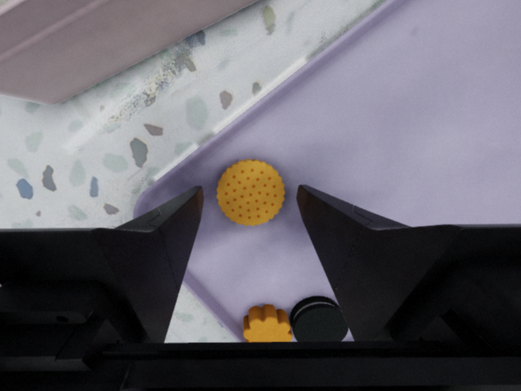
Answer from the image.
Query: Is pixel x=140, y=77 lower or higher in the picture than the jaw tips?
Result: higher
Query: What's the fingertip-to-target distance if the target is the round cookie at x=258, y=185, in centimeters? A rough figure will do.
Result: approximately 1 cm
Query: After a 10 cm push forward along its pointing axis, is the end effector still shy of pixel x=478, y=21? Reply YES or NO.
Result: NO
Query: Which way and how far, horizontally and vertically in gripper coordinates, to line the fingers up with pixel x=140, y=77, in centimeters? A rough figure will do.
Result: left by 7 cm; up by 6 cm
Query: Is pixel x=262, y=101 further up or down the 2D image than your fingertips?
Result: up
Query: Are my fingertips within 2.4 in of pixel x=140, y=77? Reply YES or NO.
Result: NO
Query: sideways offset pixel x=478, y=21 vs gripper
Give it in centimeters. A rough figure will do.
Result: right by 13 cm
